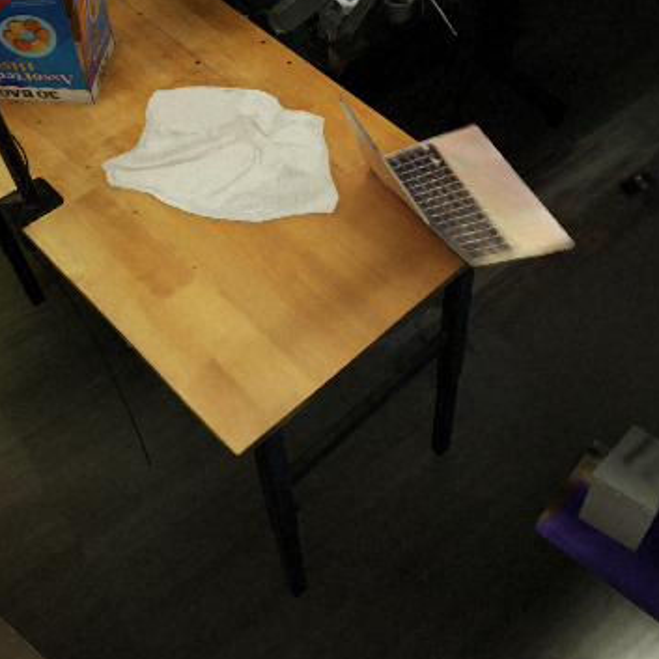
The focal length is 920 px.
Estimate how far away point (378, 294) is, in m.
1.418
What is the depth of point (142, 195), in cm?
153.2
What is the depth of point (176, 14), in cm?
183.6
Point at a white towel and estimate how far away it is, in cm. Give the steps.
Location: (262, 139)
Edge pixels: (136, 145), (328, 163)
Span in the image = √((328 − 136)² + (163 − 145)²) = 193 px
Real span ≈ 33.7 cm
Depth = focal length × real span ÷ span in the image = 920 × 33.7 ÷ 193 = 160.6 cm
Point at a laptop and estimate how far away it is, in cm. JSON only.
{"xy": [465, 213], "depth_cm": 150.5}
